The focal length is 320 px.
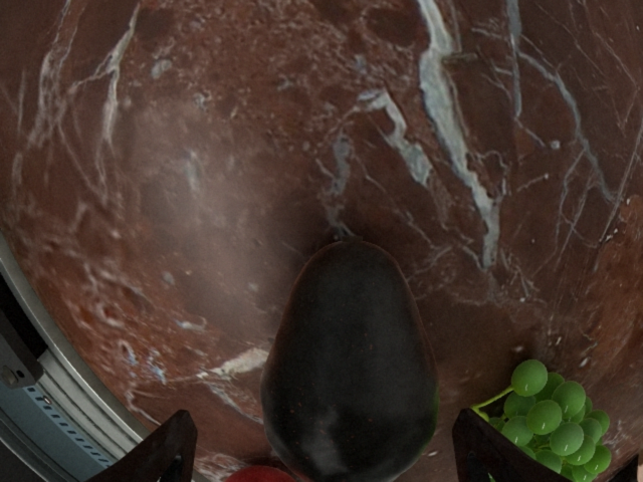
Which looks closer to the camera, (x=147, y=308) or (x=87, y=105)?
(x=87, y=105)

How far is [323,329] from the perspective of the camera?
0.081 meters

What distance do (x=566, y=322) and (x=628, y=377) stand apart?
0.128m

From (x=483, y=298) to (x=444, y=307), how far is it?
0.059 feet

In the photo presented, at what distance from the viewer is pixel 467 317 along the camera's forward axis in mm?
126

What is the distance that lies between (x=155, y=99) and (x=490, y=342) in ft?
0.570

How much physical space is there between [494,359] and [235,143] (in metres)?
0.151

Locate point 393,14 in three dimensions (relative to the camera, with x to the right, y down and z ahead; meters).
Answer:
(0.023, -0.073, 0.083)

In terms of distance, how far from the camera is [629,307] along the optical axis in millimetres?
124

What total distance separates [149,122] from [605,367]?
0.934 ft

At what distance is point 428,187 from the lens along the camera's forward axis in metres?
0.106

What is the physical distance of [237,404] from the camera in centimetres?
15.4

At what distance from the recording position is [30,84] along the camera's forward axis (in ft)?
0.296

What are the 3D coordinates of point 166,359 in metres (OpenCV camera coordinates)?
(-0.079, 0.061, 0.144)

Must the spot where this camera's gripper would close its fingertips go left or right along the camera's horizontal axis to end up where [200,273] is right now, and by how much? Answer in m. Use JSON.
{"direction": "left", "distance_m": 0.050}

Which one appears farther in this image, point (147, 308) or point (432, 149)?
point (147, 308)

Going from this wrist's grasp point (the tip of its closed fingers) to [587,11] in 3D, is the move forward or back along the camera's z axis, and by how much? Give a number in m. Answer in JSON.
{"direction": "back", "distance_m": 0.019}

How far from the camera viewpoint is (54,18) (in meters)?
0.079

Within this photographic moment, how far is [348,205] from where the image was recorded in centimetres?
10.9

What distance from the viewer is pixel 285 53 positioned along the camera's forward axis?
0.090 meters

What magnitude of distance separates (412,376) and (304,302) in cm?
3.6

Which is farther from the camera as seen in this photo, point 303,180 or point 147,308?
point 147,308

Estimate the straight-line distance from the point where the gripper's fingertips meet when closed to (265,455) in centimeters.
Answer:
12.1

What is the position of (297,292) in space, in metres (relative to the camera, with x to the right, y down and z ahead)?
(-0.007, 0.015, 0.091)

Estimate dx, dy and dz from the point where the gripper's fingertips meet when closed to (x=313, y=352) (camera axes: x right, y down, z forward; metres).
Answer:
(-0.003, -0.032, -0.011)
